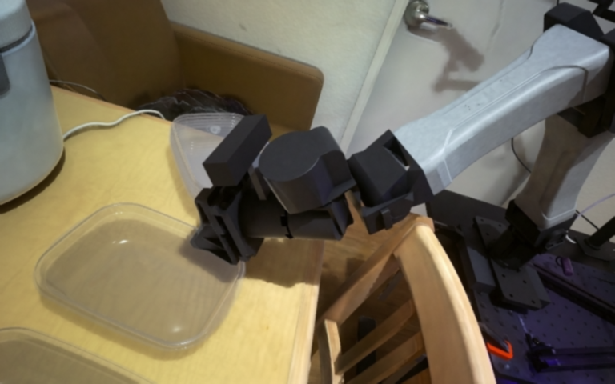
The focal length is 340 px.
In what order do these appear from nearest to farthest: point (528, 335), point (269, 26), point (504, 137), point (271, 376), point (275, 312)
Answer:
point (504, 137) < point (271, 376) < point (275, 312) < point (528, 335) < point (269, 26)

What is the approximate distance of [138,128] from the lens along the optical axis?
0.64m

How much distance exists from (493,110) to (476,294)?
40.0 centimetres

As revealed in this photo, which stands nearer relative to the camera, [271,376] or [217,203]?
[217,203]

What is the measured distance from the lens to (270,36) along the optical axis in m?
1.29

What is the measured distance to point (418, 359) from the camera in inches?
22.85

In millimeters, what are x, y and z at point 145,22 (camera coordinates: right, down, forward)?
(-520, -546, 1082)

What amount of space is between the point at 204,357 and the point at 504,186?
5.804 ft

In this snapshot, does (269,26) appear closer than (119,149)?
No

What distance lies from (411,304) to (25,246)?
50.1 cm

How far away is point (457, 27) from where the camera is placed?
1.31 metres

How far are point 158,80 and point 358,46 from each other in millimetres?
728

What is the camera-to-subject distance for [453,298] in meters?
0.40

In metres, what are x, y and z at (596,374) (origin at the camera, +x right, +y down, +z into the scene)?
(0.454, 0.287, 0.529)

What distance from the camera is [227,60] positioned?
1.29m

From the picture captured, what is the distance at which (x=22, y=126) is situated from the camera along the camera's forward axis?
0.40m

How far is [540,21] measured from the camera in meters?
1.26
